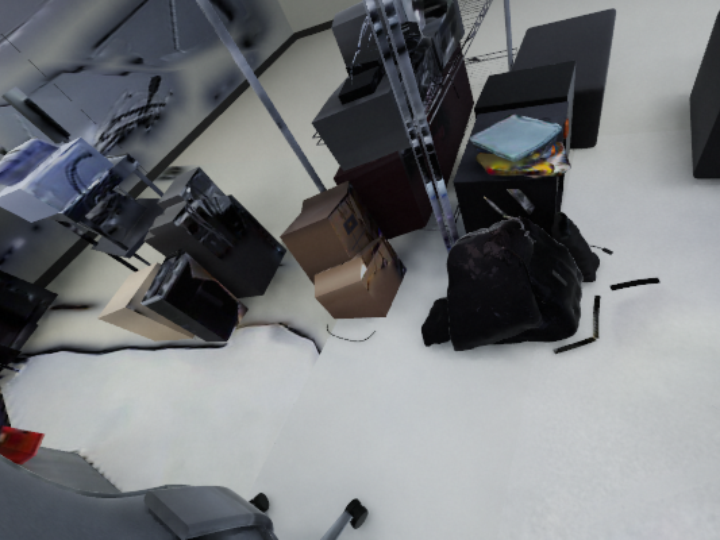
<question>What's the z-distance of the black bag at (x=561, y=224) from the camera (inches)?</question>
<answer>41.4</answer>
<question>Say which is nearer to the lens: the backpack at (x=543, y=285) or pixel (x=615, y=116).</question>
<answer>backpack at (x=543, y=285)</answer>
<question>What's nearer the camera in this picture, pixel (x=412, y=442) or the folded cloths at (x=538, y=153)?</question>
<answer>folded cloths at (x=538, y=153)</answer>
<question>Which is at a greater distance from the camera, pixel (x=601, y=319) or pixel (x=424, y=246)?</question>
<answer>pixel (x=424, y=246)</answer>
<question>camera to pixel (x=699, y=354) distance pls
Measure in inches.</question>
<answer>37.6</answer>
